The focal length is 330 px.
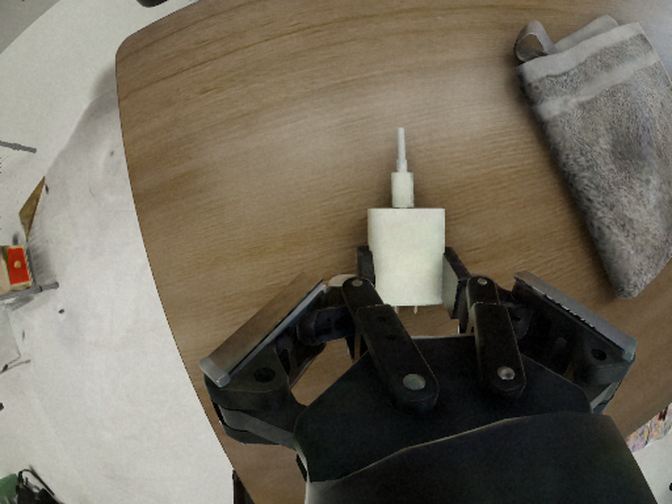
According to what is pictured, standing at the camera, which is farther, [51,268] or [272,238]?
[51,268]

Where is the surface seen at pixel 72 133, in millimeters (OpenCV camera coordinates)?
(-970, -438, 895)

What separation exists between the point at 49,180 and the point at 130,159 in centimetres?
122.1

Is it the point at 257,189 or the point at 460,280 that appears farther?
the point at 257,189

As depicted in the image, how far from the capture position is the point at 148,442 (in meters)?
0.975

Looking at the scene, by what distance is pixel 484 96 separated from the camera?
6.96 inches

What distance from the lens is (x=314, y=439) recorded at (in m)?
0.066

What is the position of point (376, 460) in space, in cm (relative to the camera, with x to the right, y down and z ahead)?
(0.8, 4.4, 6.0)

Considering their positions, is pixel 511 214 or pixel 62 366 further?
pixel 62 366

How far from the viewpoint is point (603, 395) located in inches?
2.98

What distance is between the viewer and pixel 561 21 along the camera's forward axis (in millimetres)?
168

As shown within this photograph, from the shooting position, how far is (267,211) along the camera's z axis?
187 millimetres

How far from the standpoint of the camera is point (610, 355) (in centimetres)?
7.6

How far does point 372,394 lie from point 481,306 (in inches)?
1.91

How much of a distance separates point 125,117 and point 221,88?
75mm

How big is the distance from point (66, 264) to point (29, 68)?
3.208 feet

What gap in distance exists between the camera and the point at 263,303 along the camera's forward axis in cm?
19.1
